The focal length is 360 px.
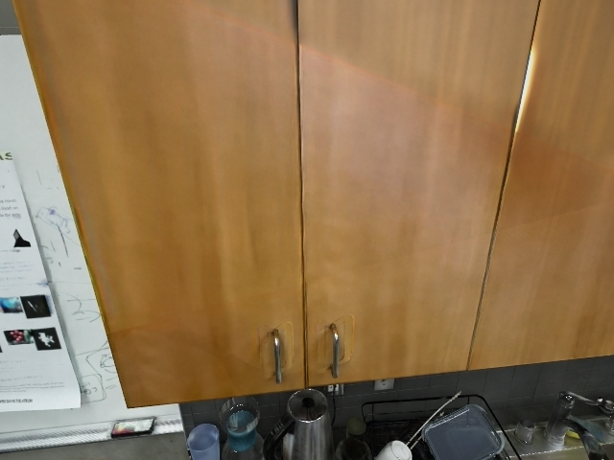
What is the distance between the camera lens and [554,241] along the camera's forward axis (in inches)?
26.16

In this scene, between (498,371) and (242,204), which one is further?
(498,371)

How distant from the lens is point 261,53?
1.598ft

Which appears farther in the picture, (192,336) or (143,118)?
(192,336)

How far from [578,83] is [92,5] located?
0.694 metres

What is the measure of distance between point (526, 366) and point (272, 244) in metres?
1.082

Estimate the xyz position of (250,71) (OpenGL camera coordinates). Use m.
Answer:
(-0.077, 0.217, -0.494)

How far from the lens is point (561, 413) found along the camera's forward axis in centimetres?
110.3

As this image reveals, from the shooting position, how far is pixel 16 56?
82.6 centimetres

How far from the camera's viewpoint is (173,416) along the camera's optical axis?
1290mm

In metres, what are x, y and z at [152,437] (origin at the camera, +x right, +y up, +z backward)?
(-0.575, -0.771, -1.341)

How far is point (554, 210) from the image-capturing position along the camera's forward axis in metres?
0.639

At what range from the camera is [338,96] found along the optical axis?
52.3cm

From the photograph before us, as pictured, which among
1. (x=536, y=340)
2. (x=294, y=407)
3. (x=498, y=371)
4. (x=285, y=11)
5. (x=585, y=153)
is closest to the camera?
(x=285, y=11)

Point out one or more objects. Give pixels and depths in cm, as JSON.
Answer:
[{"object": "cabinet door", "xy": [173, 155], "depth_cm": 52.3}, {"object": "clear container lid", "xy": [483, 439], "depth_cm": 101.3}, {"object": "tap handle", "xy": [566, 397], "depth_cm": 108.7}, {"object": "tap spout", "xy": [594, 446], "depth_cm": 91.2}, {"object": "blue plastic cup", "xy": [206, 435], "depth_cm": 110.9}]

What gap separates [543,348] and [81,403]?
4.529 ft

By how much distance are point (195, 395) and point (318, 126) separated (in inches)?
21.56

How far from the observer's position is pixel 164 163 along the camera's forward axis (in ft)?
1.724
